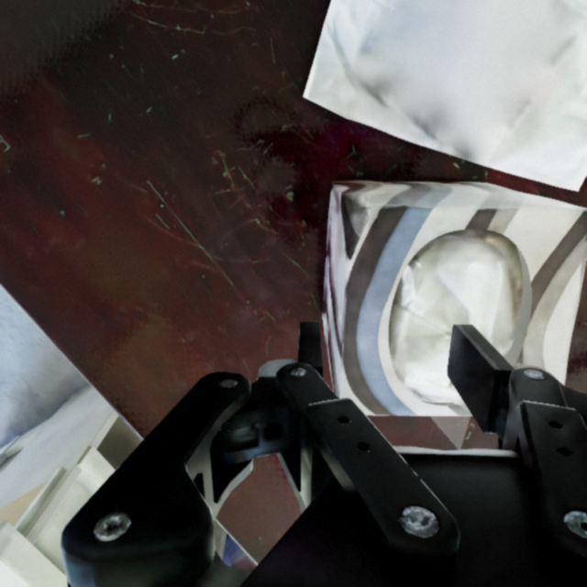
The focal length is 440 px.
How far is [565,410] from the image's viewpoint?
0.316 feet

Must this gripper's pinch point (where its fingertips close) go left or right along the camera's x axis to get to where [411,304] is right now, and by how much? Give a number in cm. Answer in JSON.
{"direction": "right", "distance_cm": 2.3}

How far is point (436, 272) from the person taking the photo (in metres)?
0.213

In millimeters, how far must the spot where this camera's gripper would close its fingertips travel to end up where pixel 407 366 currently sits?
64

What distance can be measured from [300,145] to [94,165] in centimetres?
15.1

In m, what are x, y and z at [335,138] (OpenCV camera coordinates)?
(0.030, -0.110, 0.317)

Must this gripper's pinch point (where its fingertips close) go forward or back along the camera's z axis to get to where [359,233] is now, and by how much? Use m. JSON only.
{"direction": "forward", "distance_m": 0.038}

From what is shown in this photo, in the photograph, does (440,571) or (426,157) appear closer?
(440,571)

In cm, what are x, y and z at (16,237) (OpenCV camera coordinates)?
(-21.2, -4.3, 34.0)

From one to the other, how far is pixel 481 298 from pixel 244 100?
0.207 m

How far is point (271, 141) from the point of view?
0.318 metres

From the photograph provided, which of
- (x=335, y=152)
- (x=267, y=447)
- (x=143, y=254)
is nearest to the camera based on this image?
(x=267, y=447)

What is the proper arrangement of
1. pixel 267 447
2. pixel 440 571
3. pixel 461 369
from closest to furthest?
1. pixel 440 571
2. pixel 267 447
3. pixel 461 369

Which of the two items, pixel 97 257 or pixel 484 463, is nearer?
pixel 484 463

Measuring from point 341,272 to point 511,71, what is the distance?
0.661ft

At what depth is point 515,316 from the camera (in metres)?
0.228

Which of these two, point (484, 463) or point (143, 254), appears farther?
point (143, 254)

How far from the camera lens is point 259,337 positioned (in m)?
0.365

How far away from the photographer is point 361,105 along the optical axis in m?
0.306

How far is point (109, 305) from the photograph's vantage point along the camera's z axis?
1.171 ft

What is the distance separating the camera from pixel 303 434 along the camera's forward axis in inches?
3.95

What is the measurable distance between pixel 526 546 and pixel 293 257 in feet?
0.931

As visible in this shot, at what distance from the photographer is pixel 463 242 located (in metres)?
0.215

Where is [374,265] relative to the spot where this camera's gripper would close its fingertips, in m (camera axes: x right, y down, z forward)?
(0.004, -0.032, 0.040)

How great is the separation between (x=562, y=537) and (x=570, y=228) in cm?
17.5

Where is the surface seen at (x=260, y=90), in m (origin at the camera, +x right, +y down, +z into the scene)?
(-0.023, -0.141, 0.307)

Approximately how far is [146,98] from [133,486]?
29.5cm
